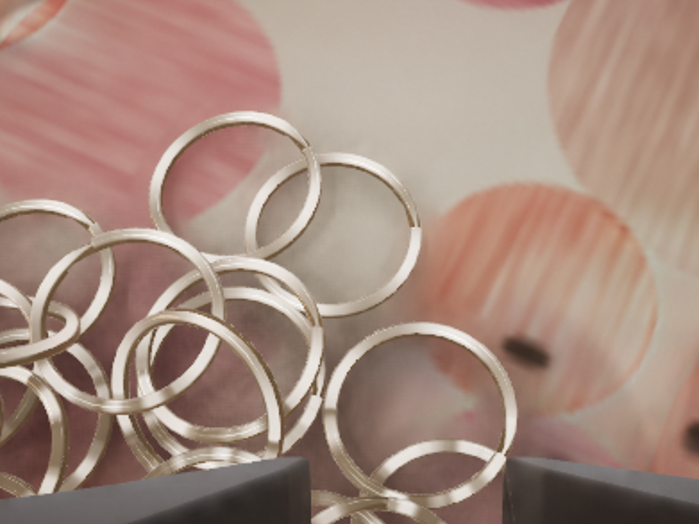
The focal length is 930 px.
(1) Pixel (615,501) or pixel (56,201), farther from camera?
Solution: pixel (56,201)
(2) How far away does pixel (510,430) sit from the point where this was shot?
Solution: roughly 117 mm
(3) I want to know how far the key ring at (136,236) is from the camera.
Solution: roughly 123 mm
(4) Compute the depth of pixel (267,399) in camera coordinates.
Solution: roughly 107 mm
